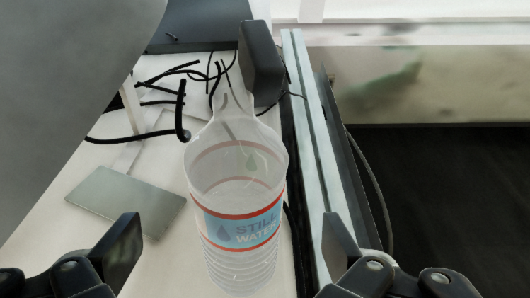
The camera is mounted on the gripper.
Do you know how wide the water bottle at (249, 170) is? Roughly is fine. ~6 cm
How much distance separates the camera from the water bottle at (249, 170)? Roughly is fine. ~17 cm
